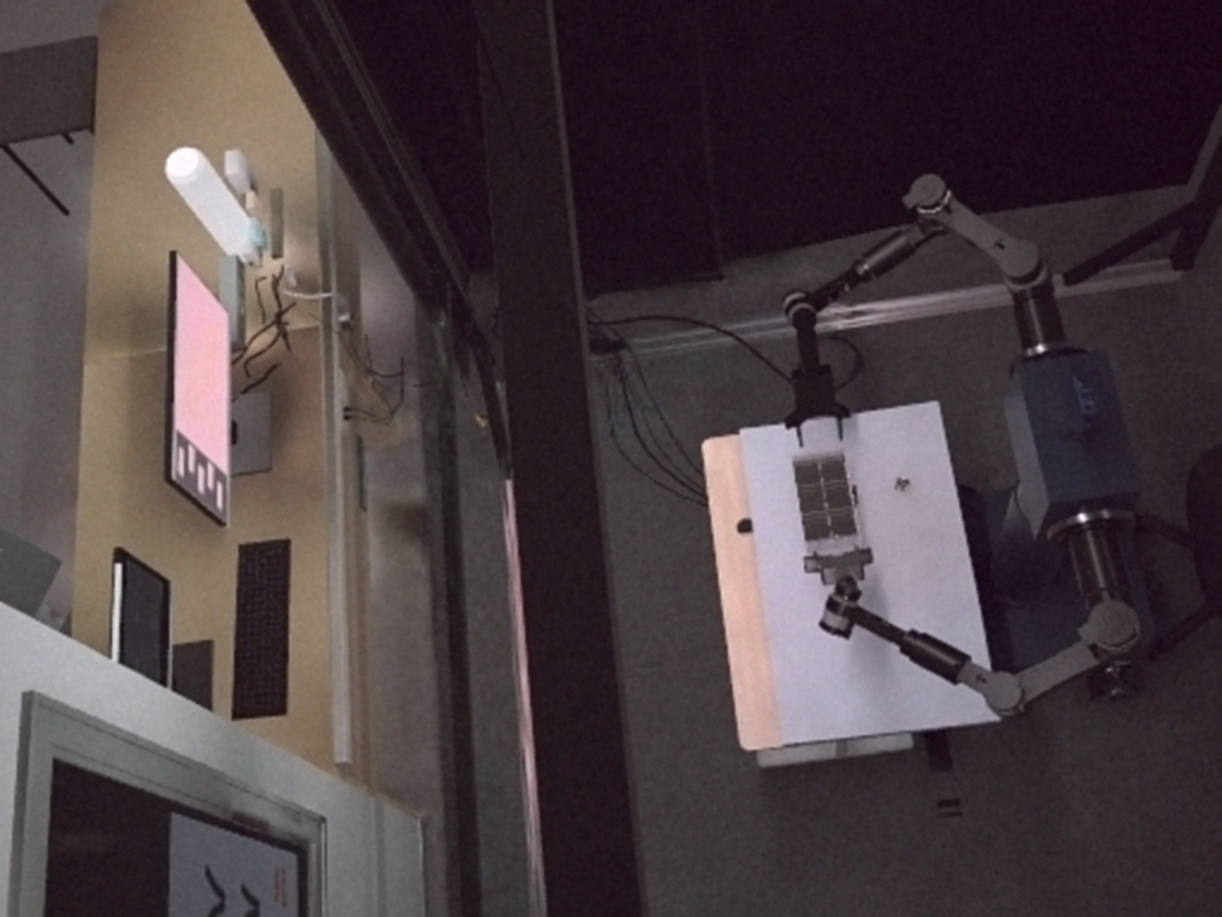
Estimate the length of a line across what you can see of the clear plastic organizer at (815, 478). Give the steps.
Physical size ≈ 25.2 cm
Edge pixels: (818, 449), (836, 553)
Size in the image = √((836 − 818)² + (553 − 449)²) = 106 px
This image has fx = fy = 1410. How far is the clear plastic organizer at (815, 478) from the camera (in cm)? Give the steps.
Distance from the camera = focal length × physical size ÷ size in the image = 1410 × 25.2 ÷ 106 = 335.2 cm
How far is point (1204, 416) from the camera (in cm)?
400.6
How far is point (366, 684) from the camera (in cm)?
366.4
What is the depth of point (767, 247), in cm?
436.1
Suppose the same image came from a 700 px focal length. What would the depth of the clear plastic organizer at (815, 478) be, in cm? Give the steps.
Distance from the camera = focal length × physical size ÷ size in the image = 700 × 25.2 ÷ 106 = 166.4 cm
